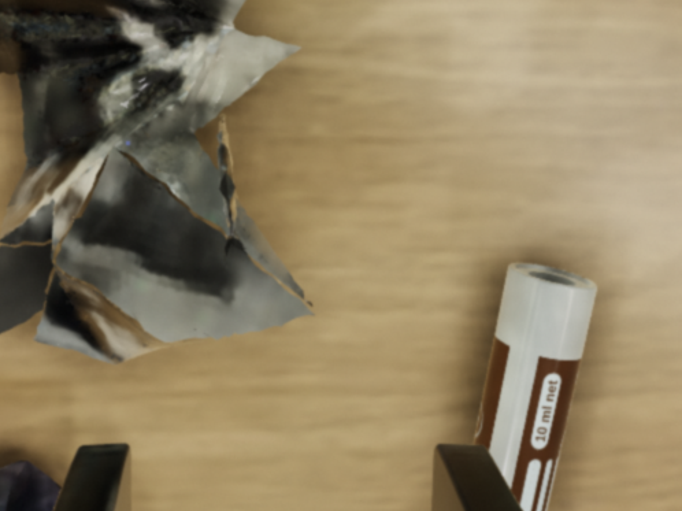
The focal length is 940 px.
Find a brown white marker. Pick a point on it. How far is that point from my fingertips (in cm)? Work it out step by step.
Where the fingertips would meet: pixel (282, 508), depth ≈ 13.5 cm
Brown white marker: pixel (529, 406), depth ≈ 19.2 cm
Forward = object depth - fingertip depth = 19.2 - 13.5 = 5.7 cm
Right of the fingertips ≈ 5.3 cm
Down from the fingertips ≈ 0.2 cm
Straight-line distance = √(forward² + right² + down²) = √(5.7² + 5.3² + 0.2²) = 7.8 cm
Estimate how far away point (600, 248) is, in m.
0.207
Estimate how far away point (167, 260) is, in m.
0.161
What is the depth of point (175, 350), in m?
0.208
